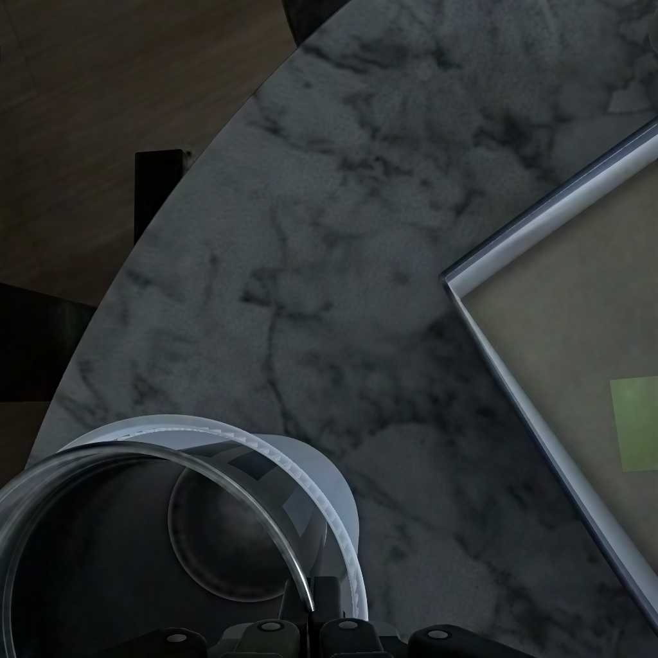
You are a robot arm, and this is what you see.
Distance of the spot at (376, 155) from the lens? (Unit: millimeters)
About 347 mm from the camera.
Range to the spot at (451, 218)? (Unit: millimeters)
It's 339 mm away.
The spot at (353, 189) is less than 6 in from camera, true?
no
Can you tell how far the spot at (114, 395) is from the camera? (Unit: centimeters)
The depth is 35.7 cm.
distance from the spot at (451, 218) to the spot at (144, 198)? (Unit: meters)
Looks like 0.762 m.
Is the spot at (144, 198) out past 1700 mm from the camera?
no
